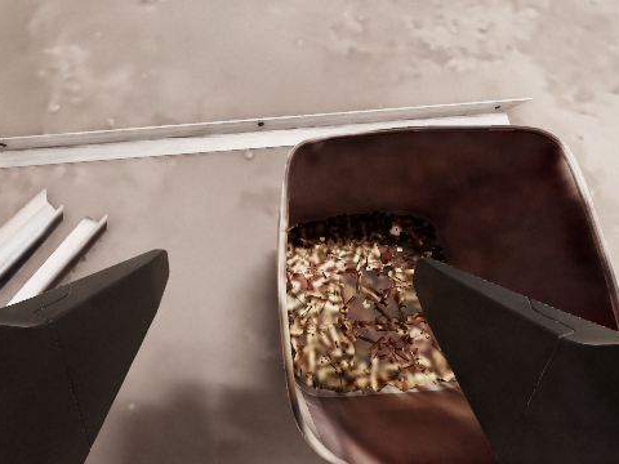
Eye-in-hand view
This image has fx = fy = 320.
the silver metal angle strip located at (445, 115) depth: 0.32 metres
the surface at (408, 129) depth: 0.13 metres
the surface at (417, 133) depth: 0.13 metres
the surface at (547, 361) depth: 0.07 metres
